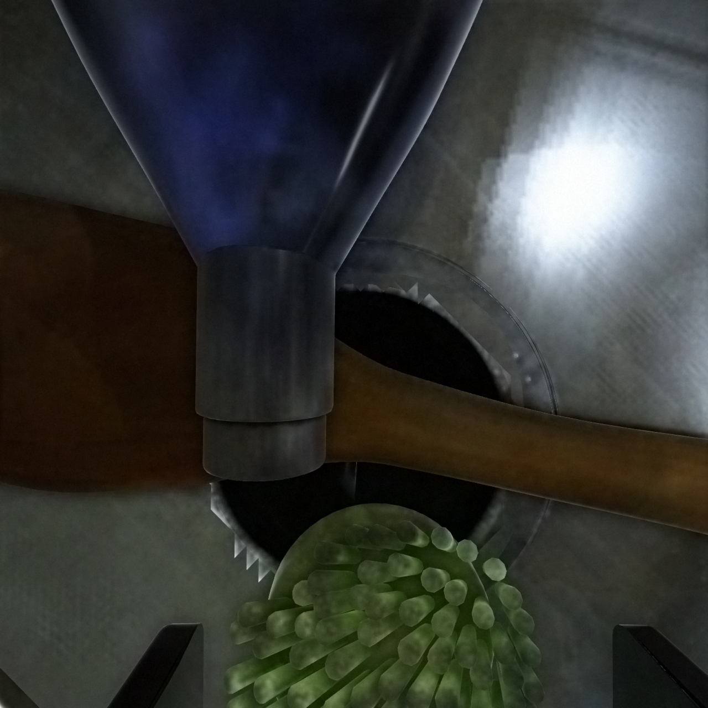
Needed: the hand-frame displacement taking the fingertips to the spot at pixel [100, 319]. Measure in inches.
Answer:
left: 3.1 inches, up: 2.8 inches and forward: 0.6 inches
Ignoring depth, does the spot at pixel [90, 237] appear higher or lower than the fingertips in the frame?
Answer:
higher
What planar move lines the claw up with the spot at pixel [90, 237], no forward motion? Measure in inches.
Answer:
left: 3.2 inches and up: 3.7 inches
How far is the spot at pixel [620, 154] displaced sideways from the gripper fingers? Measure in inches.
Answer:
right: 2.7 inches
